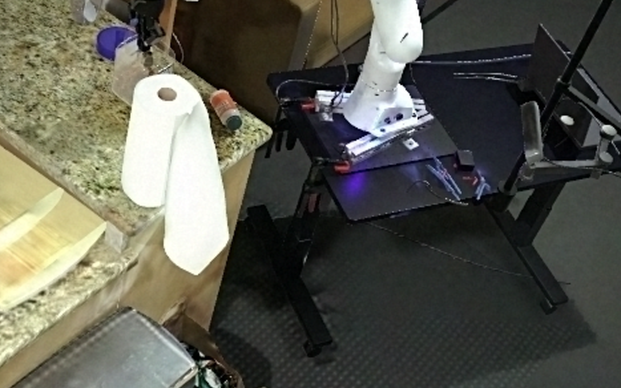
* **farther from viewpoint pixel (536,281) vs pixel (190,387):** pixel (536,281)
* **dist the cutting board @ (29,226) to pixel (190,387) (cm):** 53
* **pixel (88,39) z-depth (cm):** 259
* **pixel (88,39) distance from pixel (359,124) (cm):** 77
